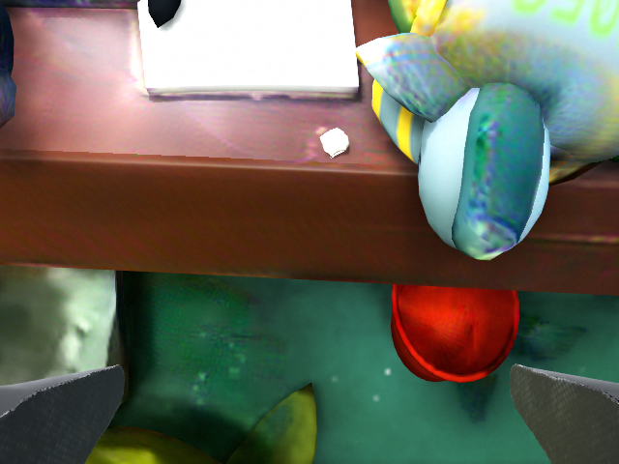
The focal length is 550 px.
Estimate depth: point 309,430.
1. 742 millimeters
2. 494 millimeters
1
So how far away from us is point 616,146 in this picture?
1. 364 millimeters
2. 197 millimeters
2
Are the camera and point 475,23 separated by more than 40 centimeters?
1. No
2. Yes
1
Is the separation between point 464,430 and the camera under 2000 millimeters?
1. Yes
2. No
1
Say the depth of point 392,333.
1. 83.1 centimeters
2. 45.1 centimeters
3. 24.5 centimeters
1
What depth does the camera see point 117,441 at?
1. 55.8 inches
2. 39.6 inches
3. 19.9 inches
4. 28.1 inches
3
